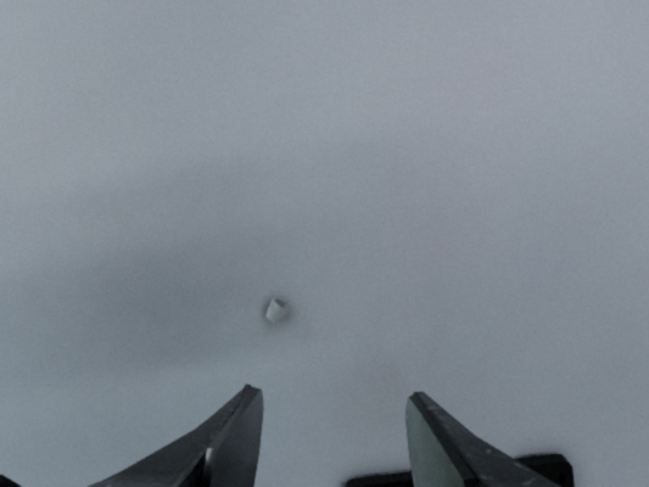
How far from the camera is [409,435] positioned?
13.8 cm

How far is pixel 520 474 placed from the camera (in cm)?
8.4

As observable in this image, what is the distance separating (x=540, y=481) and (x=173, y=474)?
63 mm

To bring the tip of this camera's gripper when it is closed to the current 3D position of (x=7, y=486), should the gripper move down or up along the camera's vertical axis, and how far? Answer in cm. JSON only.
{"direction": "up", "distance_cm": 2.4}

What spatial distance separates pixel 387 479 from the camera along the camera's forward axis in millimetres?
423

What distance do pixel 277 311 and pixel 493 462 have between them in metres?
0.302

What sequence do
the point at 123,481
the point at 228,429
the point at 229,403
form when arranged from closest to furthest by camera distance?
the point at 123,481 → the point at 228,429 → the point at 229,403

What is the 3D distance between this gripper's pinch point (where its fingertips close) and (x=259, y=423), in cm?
2.5

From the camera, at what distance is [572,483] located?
1.365ft

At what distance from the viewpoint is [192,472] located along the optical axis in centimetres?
8.3

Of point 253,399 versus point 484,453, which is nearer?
point 484,453

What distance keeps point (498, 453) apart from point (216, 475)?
55 mm

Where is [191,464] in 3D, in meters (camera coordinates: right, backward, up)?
(-0.025, -0.086, -0.041)

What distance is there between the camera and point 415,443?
0.129 meters

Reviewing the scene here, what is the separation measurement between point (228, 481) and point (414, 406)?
0.054 metres

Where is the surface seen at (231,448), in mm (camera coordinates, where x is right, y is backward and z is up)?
(-20, -101, -45)

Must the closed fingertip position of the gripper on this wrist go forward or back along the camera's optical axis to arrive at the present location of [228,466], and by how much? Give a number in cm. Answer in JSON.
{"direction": "back", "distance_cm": 4.1}

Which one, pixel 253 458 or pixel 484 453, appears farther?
pixel 253 458

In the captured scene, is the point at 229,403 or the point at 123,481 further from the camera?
the point at 229,403

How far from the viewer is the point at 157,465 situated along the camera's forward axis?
0.085 m

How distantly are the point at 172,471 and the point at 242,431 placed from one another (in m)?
0.032

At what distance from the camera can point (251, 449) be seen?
0.417 ft

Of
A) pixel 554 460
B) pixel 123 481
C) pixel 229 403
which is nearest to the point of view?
pixel 123 481

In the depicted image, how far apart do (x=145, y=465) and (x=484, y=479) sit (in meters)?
0.060

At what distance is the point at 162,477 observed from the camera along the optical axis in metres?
0.080

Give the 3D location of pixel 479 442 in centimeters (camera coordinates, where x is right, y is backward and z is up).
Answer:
(3.2, -9.9, -4.2)

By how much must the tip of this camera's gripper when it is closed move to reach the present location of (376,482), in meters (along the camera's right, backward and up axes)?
(0.044, -0.281, -0.173)
